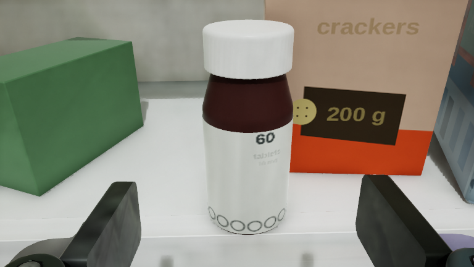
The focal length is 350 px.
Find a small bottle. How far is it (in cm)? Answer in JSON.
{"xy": [245, 149], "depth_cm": 17.4}
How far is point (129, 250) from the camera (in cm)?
10.2
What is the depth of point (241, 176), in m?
0.181
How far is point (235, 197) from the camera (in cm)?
18.8
